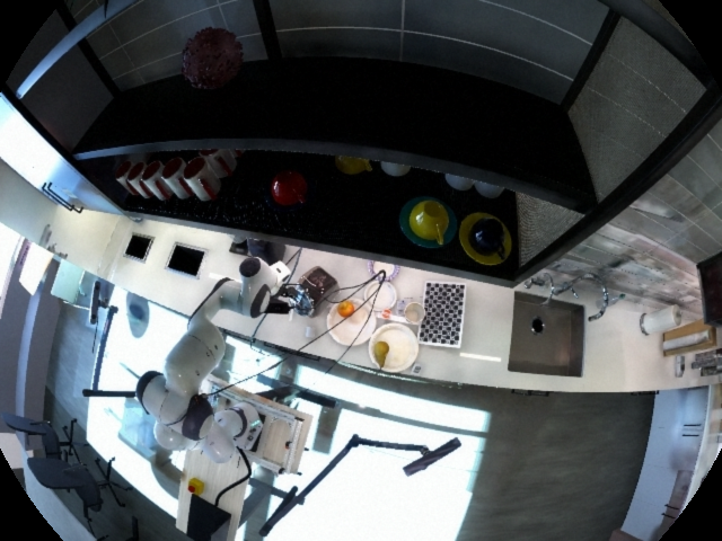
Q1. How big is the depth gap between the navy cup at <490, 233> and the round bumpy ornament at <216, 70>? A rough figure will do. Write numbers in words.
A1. nineteen centimetres

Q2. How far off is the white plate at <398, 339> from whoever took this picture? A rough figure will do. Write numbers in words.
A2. one hundred twenty-one centimetres

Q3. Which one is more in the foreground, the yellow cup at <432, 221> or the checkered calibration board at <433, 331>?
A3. the yellow cup

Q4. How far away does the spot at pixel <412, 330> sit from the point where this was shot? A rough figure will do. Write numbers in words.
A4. one hundred twenty-two centimetres

